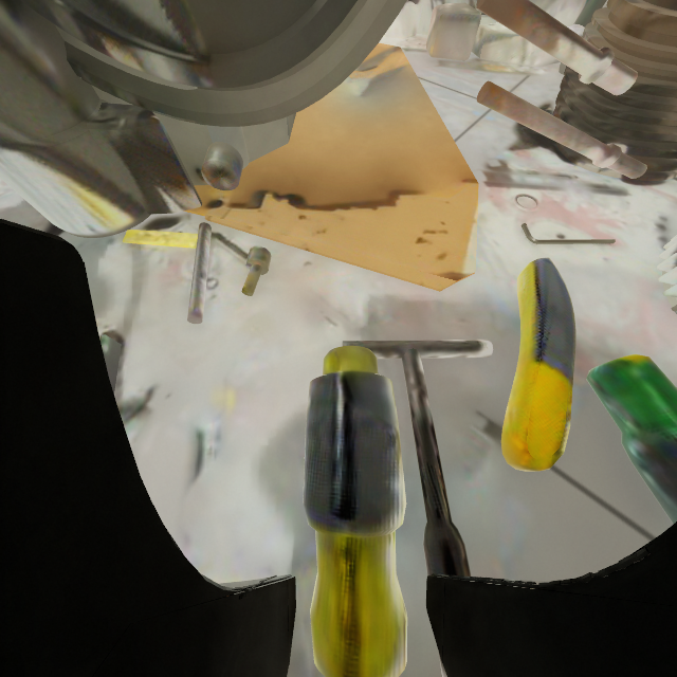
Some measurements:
1. Which object has the greater depth, the small whitish container near (455, 30) or the spot at (66, 44)?
small whitish container near (455, 30)
2. What distance separates the yellow strip near (146, 235) from the camera (meters)? Leave out the unit.
0.189
3. Can you tell if the spot at (331, 579) is more than 0.04 m away from the camera?
Yes.
4. How far away from the viewer does the thin steel rod near (201, 279) sit (meters)? Leave out the unit.
0.166
